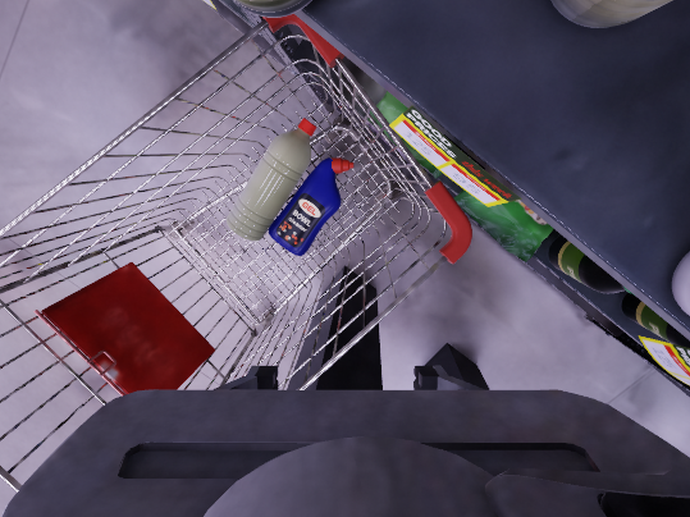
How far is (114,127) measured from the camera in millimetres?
1111

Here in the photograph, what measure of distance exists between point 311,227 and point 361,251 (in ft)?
1.70

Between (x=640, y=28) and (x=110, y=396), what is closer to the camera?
(x=640, y=28)

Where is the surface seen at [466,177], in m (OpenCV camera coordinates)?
(0.097, -0.065, 0.280)

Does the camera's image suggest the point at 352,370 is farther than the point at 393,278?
No

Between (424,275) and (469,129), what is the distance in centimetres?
18.4

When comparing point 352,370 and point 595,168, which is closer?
point 595,168

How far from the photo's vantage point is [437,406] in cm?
13.4

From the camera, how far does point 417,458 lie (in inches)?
2.62

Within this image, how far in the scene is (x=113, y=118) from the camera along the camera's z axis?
110.4 cm

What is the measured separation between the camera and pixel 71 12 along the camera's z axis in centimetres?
102.7

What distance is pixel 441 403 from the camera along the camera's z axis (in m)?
0.14

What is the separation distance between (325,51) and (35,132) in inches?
51.84

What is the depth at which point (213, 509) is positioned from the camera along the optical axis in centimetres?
7.0

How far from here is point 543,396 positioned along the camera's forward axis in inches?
5.61

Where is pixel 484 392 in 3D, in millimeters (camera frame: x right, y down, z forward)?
(58, 56, 146)

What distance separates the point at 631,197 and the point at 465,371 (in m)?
0.96

